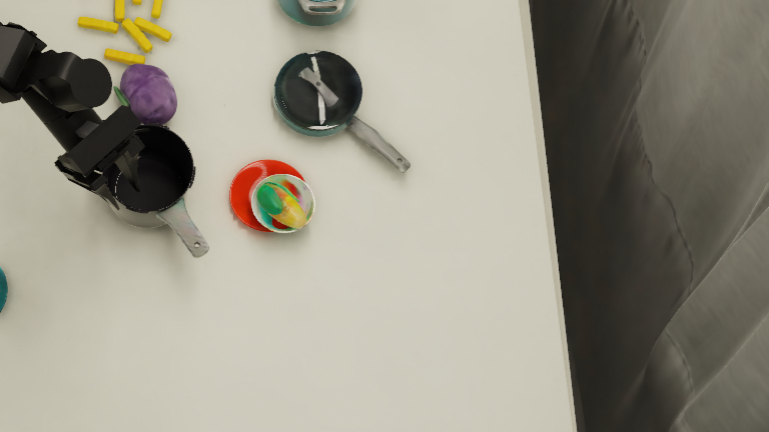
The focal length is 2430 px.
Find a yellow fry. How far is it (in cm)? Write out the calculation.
Location: (146, 42)
Endpoints: (124, 20), (150, 50)
Apparent span = √((150 - 124)² + (50 - 20)²) = 40 px
True span ≈ 5.4 cm
Distance = focal length · true span / apparent span = 2430 · 5.4 / 40 = 328.1 cm
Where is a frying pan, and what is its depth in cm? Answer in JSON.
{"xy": [375, 140], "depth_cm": 310.4}
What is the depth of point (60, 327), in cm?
299.6
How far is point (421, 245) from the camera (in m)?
3.09
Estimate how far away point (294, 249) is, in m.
3.07
